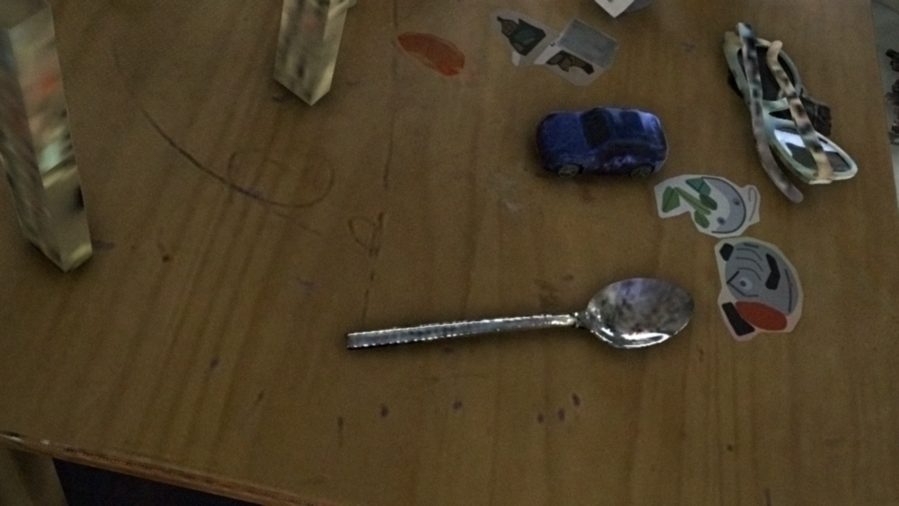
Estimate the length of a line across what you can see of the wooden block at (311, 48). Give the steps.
Real size ≈ 2.9 cm
Endpoints: (278, 41), (337, 54)
Size in pixels = √((337 - 278)² + (54 - 41)²) = 60 px
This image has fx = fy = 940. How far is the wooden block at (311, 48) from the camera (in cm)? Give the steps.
Depth = focal length · real size / size in pixels = 940 · 2.9 / 60 = 45.4 cm
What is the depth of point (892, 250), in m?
0.514
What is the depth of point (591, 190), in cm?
48.4
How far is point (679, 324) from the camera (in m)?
0.437
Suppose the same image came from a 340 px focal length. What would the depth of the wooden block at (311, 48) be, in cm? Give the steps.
Depth = focal length · real size / size in pixels = 340 · 2.9 / 60 = 16.4 cm
